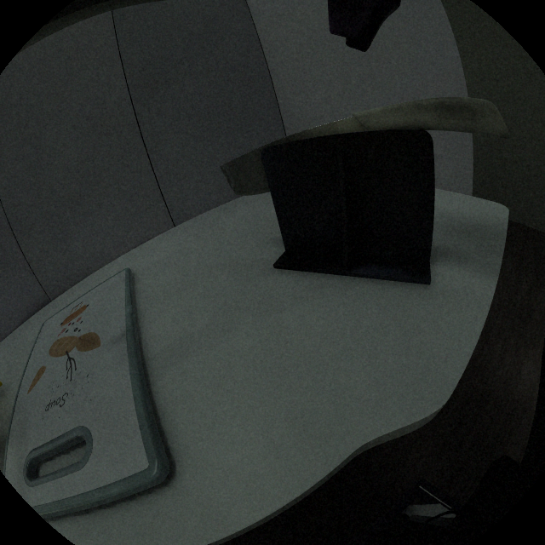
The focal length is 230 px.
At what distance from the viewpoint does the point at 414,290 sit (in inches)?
6.64

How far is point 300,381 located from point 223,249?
23.9cm

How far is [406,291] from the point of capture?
171 mm

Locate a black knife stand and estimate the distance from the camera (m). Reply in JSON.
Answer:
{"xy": [378, 235], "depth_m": 0.199}

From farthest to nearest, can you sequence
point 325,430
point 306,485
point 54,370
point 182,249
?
1. point 182,249
2. point 54,370
3. point 325,430
4. point 306,485

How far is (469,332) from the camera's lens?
118 mm

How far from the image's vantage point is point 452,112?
0.342 ft

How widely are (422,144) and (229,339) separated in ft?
0.716

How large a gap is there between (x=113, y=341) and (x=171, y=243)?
271 mm

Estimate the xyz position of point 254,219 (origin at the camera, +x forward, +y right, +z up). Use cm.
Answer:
(41.2, -3.3, 9.6)

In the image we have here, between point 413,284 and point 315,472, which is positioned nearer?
point 315,472

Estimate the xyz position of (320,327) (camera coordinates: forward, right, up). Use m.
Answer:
(0.167, 0.036, -0.041)

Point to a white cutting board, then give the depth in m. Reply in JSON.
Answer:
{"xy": [99, 389], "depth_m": 0.139}

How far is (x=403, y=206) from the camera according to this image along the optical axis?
17.1cm

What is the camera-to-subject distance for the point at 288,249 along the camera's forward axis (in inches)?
10.44

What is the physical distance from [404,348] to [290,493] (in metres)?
0.110

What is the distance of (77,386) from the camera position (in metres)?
0.143

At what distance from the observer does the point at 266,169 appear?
216mm

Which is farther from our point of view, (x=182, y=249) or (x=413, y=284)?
(x=182, y=249)
